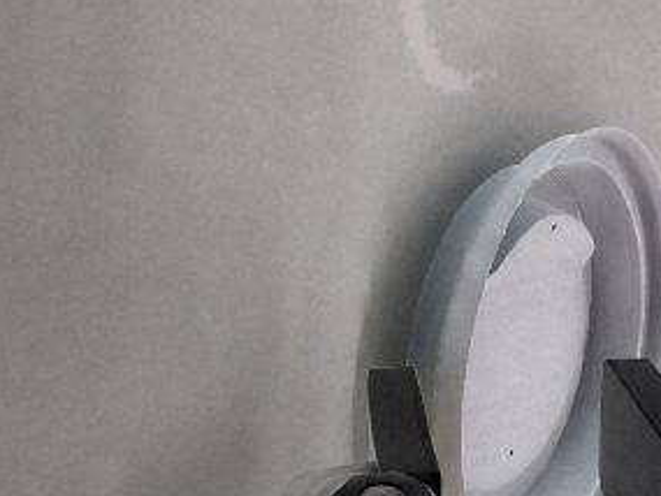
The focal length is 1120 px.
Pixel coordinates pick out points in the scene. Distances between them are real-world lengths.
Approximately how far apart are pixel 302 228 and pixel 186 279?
0.025 m

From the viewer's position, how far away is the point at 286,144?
17.0 cm

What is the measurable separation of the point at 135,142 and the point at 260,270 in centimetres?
3.2

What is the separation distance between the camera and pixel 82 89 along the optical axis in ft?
0.459

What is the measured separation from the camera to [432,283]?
0.202 meters

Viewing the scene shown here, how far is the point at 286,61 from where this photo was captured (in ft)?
0.550

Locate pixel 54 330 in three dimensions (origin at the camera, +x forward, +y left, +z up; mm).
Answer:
(142, 34, -10)

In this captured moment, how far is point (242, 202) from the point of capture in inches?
6.48

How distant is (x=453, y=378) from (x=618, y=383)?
3.7 cm

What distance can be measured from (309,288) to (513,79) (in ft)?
0.227

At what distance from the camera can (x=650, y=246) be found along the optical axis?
25.3 cm

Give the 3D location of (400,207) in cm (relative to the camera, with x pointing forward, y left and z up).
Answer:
(19.6, -1.2, 0.7)

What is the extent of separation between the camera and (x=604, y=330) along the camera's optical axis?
260 mm

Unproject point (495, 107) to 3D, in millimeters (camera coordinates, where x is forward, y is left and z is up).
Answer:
(216, -32, 27)

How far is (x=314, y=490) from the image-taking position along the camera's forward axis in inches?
5.30

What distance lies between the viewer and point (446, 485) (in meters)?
0.195
